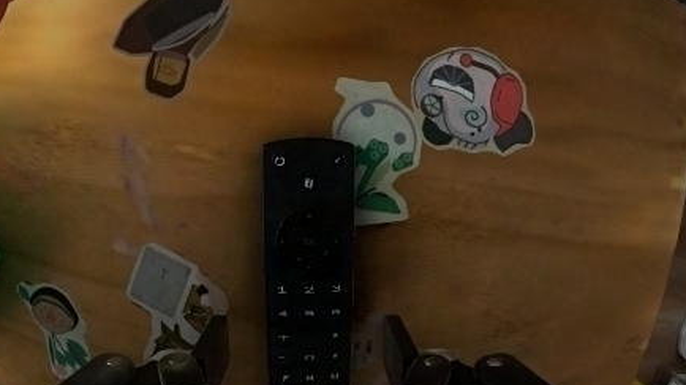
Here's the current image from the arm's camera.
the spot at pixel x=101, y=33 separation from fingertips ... 0.16m
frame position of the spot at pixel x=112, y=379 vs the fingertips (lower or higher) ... lower
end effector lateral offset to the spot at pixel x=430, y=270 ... 0.06m to the right
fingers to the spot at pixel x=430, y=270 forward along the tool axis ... 0.02m
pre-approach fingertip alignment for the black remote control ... 0.00m to the left / 0.01m up
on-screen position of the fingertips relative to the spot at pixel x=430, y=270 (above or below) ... below
